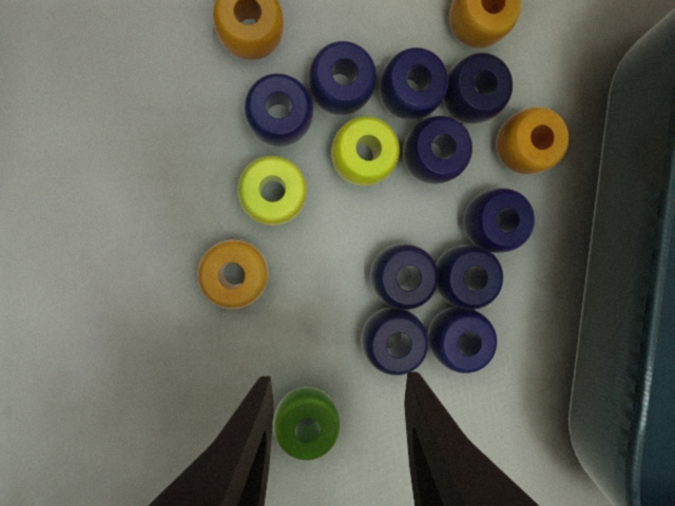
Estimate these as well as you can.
### What distance separates the orange bead at (259, 38) from the camera?
187 millimeters

### Tell me the distance from the camera to point (589, 328).
207 millimeters

### Point (589, 328) from the purple bead at (481, 351), distance?
50 millimeters

### distance camera the yellow bead at (275, 173)
190 millimeters

### I'd like the distance from the camera to the purple bead at (481, 351).
202 millimeters

### Let me know the depth of point (410, 367).
198 millimeters

### What is the depth value of point (375, 287)?
200 millimeters

### Point (644, 499) or point (663, 176): which one is nearer the camera?
point (663, 176)

